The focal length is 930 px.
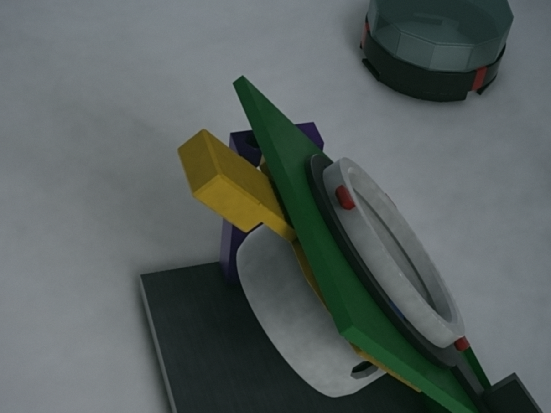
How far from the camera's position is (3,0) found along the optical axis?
1.969 ft

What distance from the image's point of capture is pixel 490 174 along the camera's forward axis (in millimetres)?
529

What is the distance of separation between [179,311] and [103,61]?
20.6 centimetres

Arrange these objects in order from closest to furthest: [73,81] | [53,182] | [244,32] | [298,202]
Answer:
[298,202] → [53,182] → [73,81] → [244,32]

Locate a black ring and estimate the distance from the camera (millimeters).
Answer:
(495, 405), 339 millimeters

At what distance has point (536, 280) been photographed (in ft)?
1.56

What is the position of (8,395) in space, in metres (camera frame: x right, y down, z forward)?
(-0.115, 0.081, 0.400)

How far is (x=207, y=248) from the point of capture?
470 mm

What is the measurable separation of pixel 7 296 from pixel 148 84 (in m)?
0.17

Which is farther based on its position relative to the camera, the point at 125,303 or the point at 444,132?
the point at 444,132

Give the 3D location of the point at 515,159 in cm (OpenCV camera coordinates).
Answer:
(13.9, -2.7, 54.1)

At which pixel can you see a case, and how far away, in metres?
(436, 310), 0.359 metres

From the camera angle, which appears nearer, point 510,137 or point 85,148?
point 85,148

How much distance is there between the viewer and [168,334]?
0.41 meters

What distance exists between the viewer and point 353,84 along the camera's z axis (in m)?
0.57

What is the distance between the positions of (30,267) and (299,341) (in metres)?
0.18

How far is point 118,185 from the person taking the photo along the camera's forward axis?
49.5 cm

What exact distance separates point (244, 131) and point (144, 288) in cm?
9.5

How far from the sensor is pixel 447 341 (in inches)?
12.86
